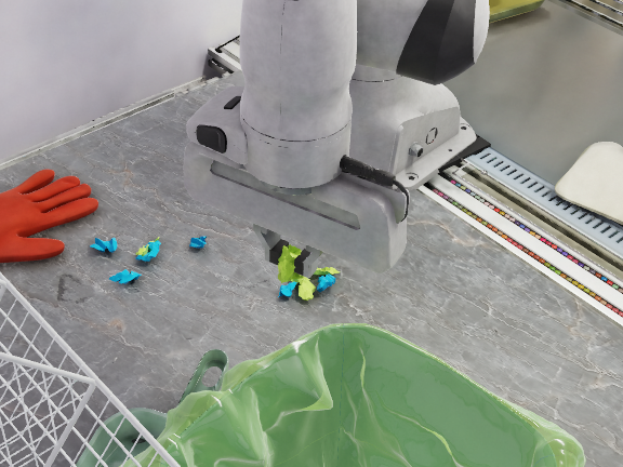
the orange glove near (43,205) camera distance = 119.2 centimetres.
d(the white wire basket near (108,394), the point at (360,315)) = 51.2 centimetres.
farther from viewpoint the white wire basket near (108,394) vs the point at (102,157) = The point at (102,157).
nearest to cam (the point at (108,257)|the point at (215,179)) = The point at (215,179).
more distant: the point at (16,422) or the point at (144,146) = The point at (144,146).
the orange glove near (43,205) → the point at (108,257) length = 10.5 centimetres.
